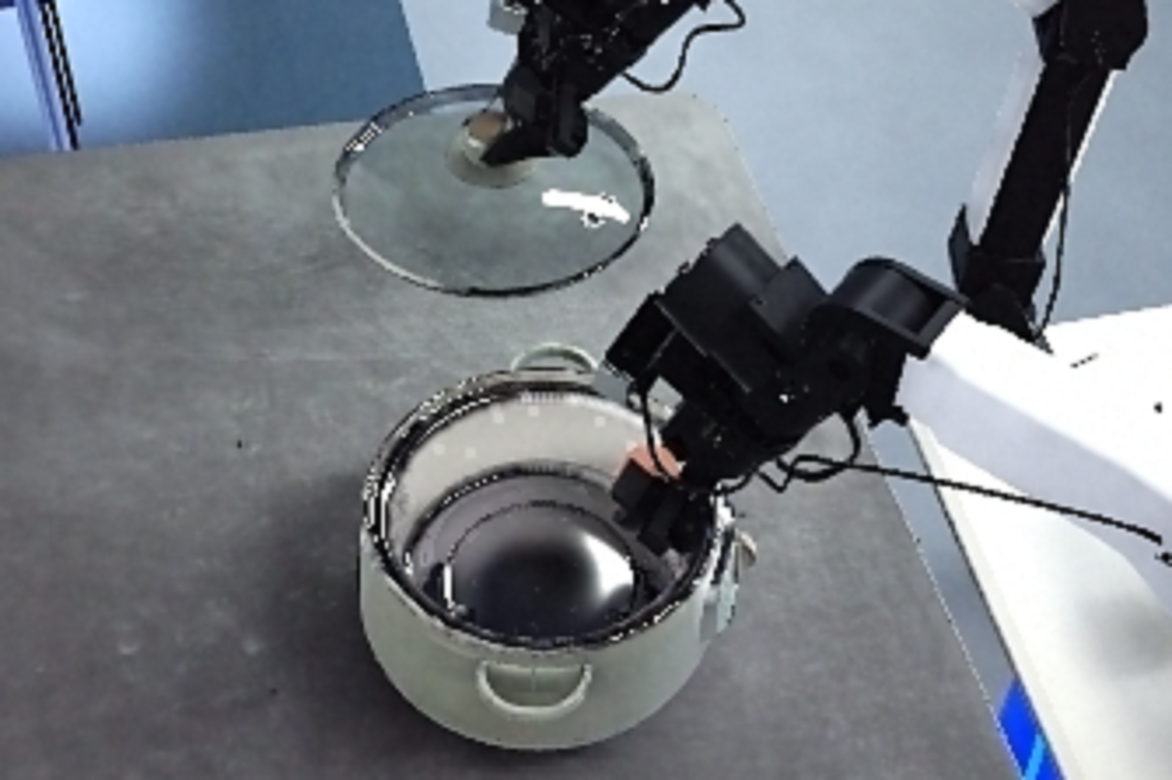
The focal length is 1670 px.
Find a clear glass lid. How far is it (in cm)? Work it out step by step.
Pixel: (544, 218)
Opposite edges: (332, 190), (653, 190)
Span in pixels = 653 − 332 = 321 px
Real span ≈ 23.4 cm
Distance from the camera = focal length × real span / span in pixels = 1670 × 23.4 / 321 = 121.7 cm
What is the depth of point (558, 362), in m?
1.369
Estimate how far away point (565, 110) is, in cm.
112.7
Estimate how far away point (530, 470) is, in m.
1.227
